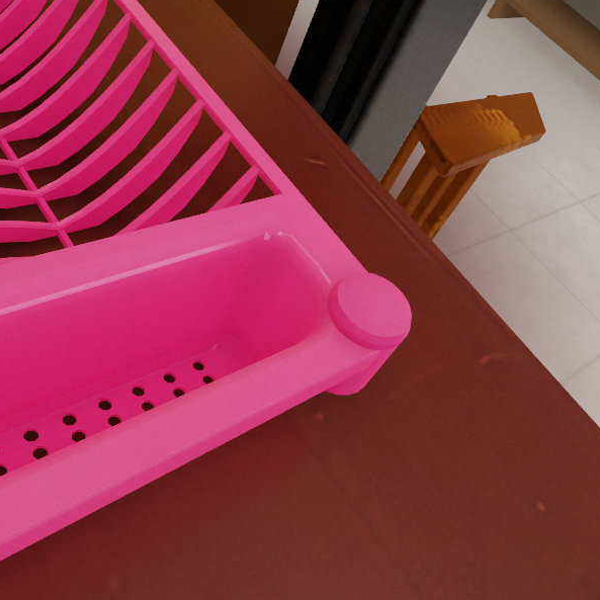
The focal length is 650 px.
[request] Which sits in front relative to the camera, the pink plastic rack at <357, 301> or the spot at pixel <204, 422>?
[reply] the spot at pixel <204, 422>
[request] Distance of the spot at pixel <72, 315> from the lens?
[reply] 19.3 centimetres
[request] Please tell me the depth of the spot at pixel <442, 164> as seen from the camera.
[reply] 101.5 centimetres
[request] Camera-to-spot at pixel <2, 406> range?
[reply] 20.3 centimetres
[request] Please tell me the depth of the spot at pixel <25, 458> as seen from the camera.
[reply] 20.8 centimetres
[request] Now find how far the pink plastic rack at <357, 301> is from the spot at pixel <464, 110>.
[reply] 102.3 centimetres
[request] Depth to the spot at pixel <181, 403>, please.
[reply] 17.4 centimetres
